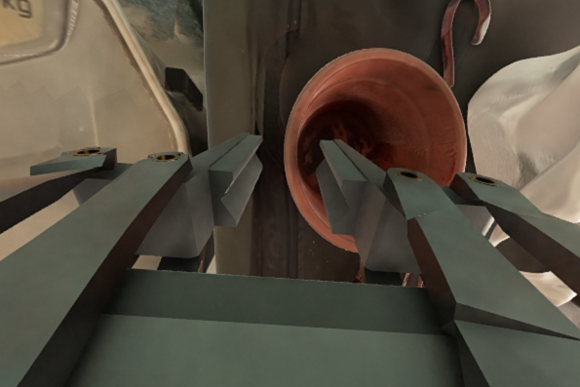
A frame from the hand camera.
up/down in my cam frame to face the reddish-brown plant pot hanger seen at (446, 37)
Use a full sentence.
In image space, the end effector points at the reddish-brown plant pot hanger seen at (446, 37) after moving up.
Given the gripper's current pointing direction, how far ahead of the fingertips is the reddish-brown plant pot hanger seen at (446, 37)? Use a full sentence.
The approach depth from the fingertips to the reddish-brown plant pot hanger seen at (446, 37) is about 5 inches.
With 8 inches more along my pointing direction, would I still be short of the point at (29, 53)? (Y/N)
N
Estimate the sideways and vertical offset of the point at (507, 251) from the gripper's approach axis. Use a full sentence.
Aligning the claw with the point at (507, 251) in the end effector's frame takes 11 inches right and 6 inches down.
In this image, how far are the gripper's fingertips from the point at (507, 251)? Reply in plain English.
Straight-line range from the fingertips to the point at (507, 251): 12 inches.
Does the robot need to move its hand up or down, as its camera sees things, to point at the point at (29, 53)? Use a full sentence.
As shown by the wrist cam, the gripper reaches the point at (29, 53) in aim by moving up.
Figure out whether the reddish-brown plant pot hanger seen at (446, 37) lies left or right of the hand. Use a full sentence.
To bring the tool in line with the reddish-brown plant pot hanger seen at (446, 37), nudge it right.
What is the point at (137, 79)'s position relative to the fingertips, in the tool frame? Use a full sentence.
To touch the point at (137, 79), the robot must shift its gripper 7 inches left, 2 inches up and 4 inches forward.
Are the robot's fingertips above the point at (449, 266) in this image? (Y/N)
Y.
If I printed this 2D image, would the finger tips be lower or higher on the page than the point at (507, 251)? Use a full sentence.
In the 2D image, the finger tips appear higher than the point at (507, 251).
